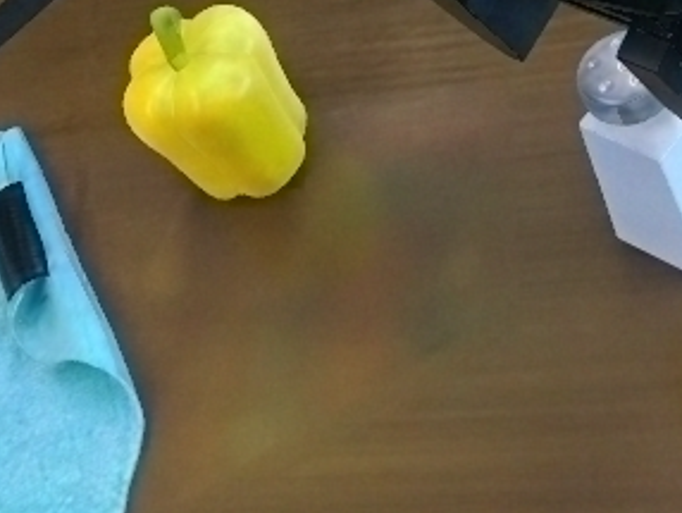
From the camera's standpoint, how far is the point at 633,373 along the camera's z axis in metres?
0.57

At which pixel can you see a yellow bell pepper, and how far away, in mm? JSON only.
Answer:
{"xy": [180, 79], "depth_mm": 624}

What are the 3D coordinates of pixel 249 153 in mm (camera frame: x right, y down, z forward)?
(-28, -31, 633)

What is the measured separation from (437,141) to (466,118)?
1.2 centimetres

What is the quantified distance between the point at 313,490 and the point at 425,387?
0.04 metres

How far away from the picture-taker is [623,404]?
1.847ft

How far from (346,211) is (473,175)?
0.137 feet

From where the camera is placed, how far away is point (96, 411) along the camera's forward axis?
2.085 ft

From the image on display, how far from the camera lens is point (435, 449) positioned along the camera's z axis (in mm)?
581

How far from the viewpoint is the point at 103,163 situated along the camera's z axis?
2.280 feet

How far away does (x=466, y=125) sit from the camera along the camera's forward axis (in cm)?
63.8

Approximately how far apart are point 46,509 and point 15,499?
0.042 ft

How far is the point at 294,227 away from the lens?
64.5 centimetres

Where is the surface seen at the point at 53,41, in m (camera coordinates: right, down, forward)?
(-0.102, -0.076, 0.738)

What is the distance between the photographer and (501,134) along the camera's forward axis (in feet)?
2.07
